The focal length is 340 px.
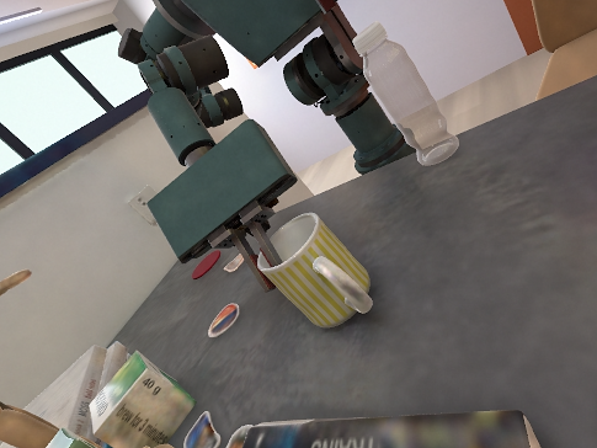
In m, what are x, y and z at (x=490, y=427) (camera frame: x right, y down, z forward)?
(0.100, 0.105, 0.180)

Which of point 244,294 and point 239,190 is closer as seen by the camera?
point 239,190

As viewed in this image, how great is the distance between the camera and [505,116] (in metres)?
0.437

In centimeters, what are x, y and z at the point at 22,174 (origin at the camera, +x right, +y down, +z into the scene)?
(-62.5, -11.6, 78.2)

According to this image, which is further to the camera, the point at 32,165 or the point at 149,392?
the point at 32,165

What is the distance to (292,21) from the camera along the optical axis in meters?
0.608

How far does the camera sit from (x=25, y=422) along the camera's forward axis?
0.288 meters

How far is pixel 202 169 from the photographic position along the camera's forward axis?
360 millimetres

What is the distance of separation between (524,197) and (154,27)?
2.707 ft

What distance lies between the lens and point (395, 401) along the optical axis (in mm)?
257

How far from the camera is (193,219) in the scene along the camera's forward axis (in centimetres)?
36.0

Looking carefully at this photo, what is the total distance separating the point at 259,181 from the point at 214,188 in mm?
50

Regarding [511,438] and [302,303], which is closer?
[511,438]

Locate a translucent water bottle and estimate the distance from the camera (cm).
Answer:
(410,108), 42.1 cm

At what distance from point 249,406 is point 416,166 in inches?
14.75

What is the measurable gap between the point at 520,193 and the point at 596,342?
0.531 feet

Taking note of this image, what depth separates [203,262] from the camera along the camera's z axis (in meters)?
0.802

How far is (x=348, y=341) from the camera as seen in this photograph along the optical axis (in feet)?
1.087

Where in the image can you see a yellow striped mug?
(339, 282)
